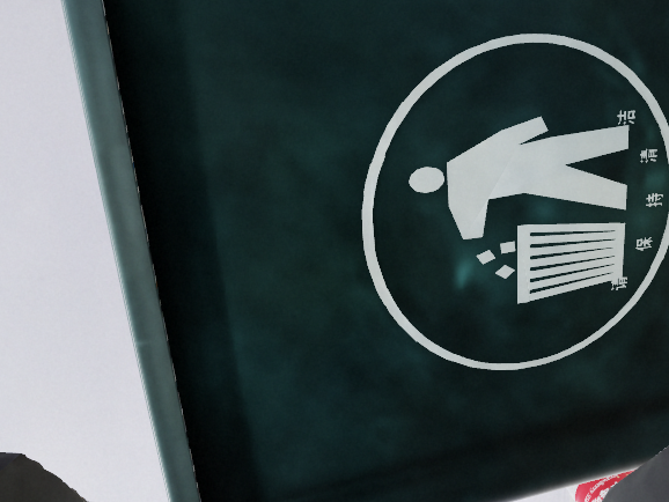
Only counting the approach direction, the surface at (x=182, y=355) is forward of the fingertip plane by 0.153 meters.
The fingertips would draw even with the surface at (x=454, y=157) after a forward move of 0.166 meters.
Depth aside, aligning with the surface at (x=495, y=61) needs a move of 0.050 meters to the right and 0.085 meters up.
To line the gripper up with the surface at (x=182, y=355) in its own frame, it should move 0.066 meters to the left and 0.020 meters down.
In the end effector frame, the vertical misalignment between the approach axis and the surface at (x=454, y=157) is 0.052 meters up.
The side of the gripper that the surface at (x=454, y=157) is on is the right.
